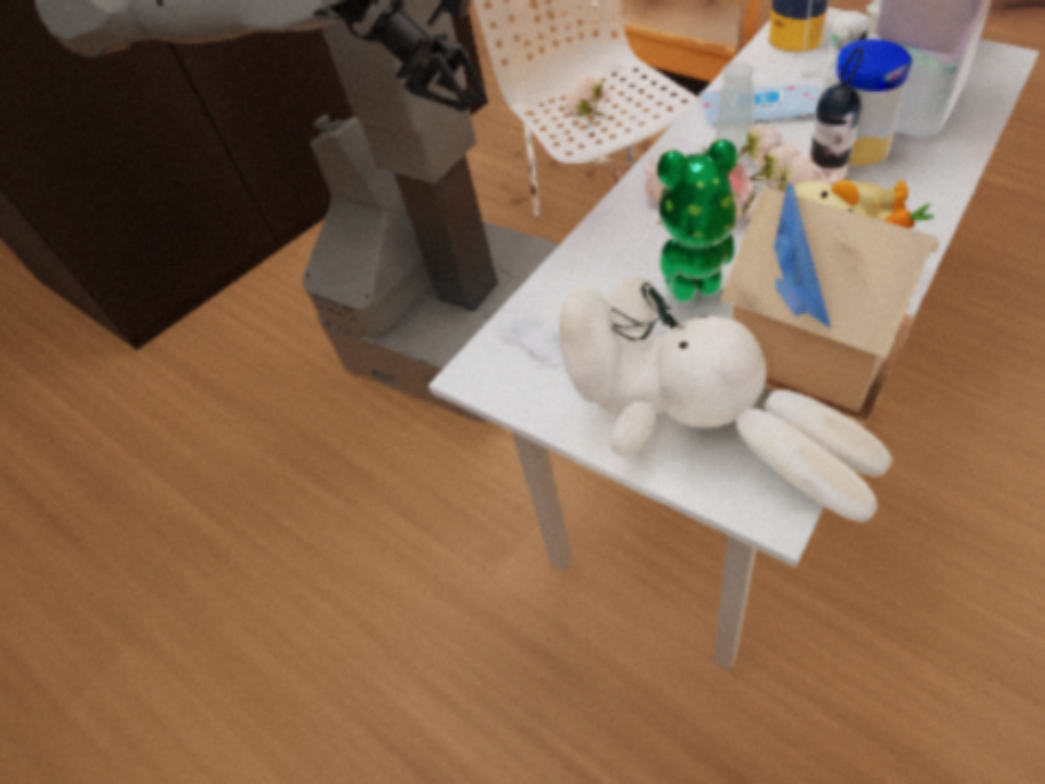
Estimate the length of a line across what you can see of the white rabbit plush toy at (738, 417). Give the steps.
Physical span ≈ 42.3 cm
Edges: (559, 332), (855, 473)
Span in the image = √((855 - 559)² + (473 - 332)²) = 328 px
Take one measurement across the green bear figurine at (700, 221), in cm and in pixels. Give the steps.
Physical span ≈ 10.4 cm
Edges: (662, 221), (735, 221)
Span in the image = 735 - 662 = 73 px
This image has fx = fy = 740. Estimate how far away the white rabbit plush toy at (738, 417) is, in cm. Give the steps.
Distance from the camera = focal length · physical span / span in the image = 740 · 42.3 / 328 = 95.4 cm
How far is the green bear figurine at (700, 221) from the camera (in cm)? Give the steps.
Distance from the camera = focal length · physical span / span in the image = 740 · 10.4 / 73 = 105.4 cm
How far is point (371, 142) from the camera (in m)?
1.532
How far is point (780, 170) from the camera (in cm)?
132.8
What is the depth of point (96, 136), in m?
1.837
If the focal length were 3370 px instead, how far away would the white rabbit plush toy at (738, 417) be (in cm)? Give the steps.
Distance from the camera = focal length · physical span / span in the image = 3370 · 42.3 / 328 = 434.6 cm
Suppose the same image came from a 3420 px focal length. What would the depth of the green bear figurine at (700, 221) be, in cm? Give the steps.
Distance from the camera = focal length · physical span / span in the image = 3420 · 10.4 / 73 = 487.2 cm
